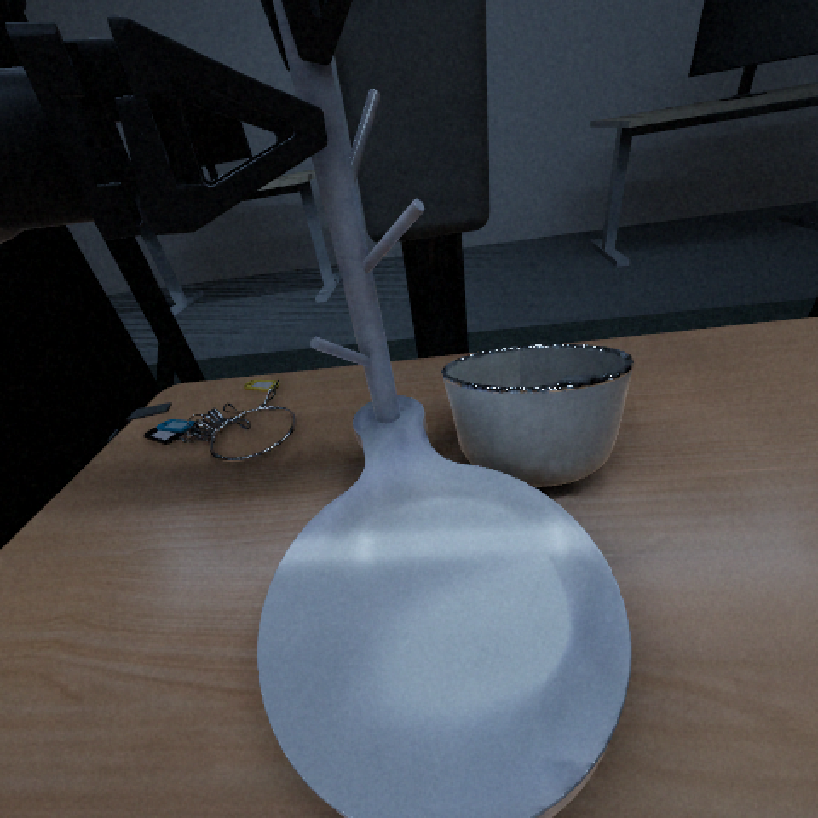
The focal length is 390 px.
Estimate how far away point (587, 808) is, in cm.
15.7
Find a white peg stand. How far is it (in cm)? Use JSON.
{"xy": [503, 617], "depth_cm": 17.6}
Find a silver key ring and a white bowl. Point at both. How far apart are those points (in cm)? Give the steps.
Silver key ring: pixel (169, 435), depth ≈ 42.4 cm
White bowl: pixel (518, 396), depth ≈ 24.0 cm
Gap across the image ≈ 32.3 cm
Depth gap = 42.4 - 24.0 = 18.4 cm
Total distance = √(gap across the image² + depth gap²) = √(32.3² + 18.4²) = 37.2 cm
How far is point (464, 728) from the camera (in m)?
0.147
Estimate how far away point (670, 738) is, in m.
0.170
